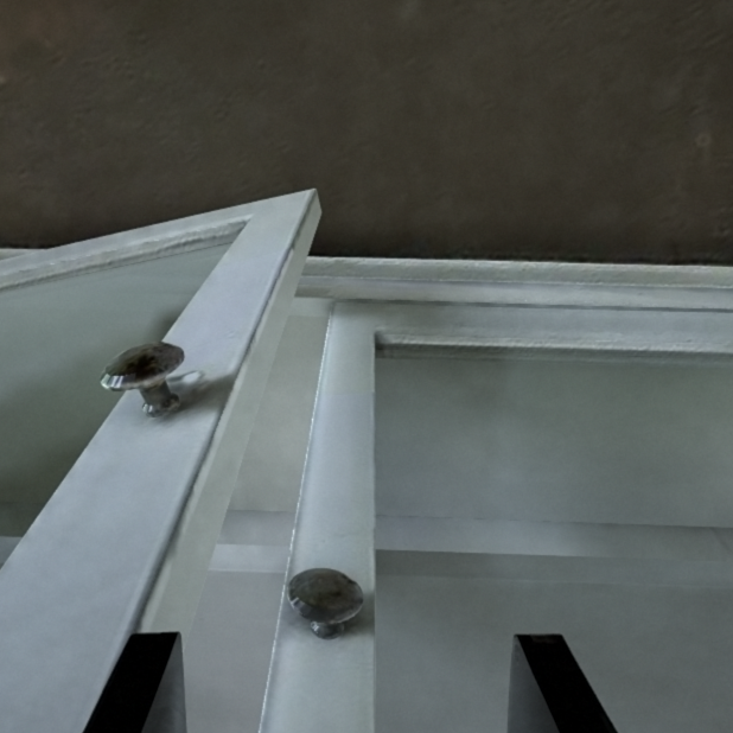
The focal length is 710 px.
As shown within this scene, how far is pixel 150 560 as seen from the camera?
0.194 metres

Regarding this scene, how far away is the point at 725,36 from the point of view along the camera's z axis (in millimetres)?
751

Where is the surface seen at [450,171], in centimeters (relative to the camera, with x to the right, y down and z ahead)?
(9.3, -21.9, 80.5)

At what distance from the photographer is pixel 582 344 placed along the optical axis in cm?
69.2

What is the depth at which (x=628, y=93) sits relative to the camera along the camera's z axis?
0.772 m

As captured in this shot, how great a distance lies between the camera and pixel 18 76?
765 mm

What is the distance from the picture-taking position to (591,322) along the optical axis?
0.738m

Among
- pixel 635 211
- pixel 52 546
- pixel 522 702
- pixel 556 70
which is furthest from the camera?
pixel 635 211

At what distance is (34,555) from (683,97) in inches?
31.19

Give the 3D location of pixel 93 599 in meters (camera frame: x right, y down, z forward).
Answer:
(-0.072, 0.062, 0.184)

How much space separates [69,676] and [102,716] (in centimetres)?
8.9

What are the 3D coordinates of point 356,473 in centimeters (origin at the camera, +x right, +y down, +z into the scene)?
(-0.7, 6.9, 45.7)

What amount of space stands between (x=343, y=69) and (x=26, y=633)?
70.4 cm

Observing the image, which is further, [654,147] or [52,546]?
[654,147]

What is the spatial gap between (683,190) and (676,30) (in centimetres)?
16.6

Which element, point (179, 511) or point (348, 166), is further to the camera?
point (348, 166)

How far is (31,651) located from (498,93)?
0.738 m

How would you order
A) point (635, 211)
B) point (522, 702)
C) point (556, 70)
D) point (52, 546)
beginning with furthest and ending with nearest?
point (635, 211)
point (556, 70)
point (52, 546)
point (522, 702)

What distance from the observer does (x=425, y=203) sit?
820 millimetres

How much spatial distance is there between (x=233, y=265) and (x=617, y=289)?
1.656 feet

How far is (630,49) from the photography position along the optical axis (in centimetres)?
75.5

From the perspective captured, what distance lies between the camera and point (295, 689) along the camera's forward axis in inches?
11.78
